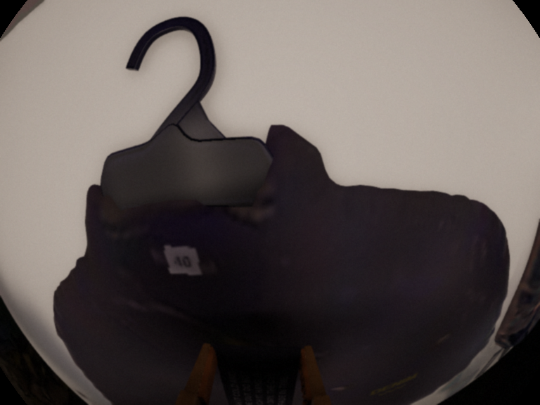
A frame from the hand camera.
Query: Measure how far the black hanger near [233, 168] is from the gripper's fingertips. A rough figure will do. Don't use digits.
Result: eleven centimetres
